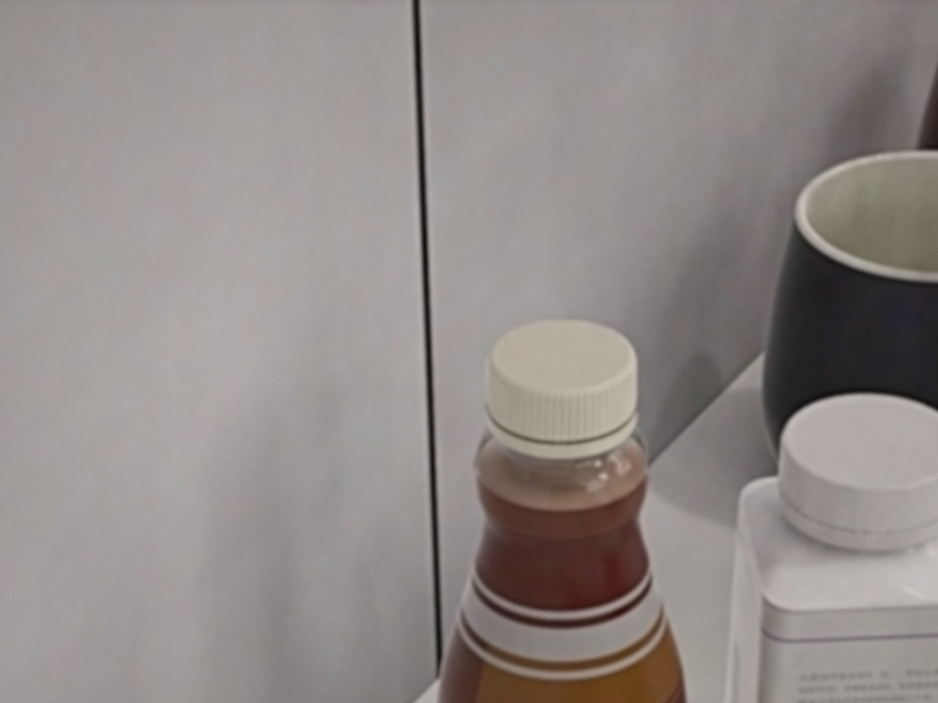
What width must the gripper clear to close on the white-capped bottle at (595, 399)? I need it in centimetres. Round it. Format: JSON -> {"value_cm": 3}
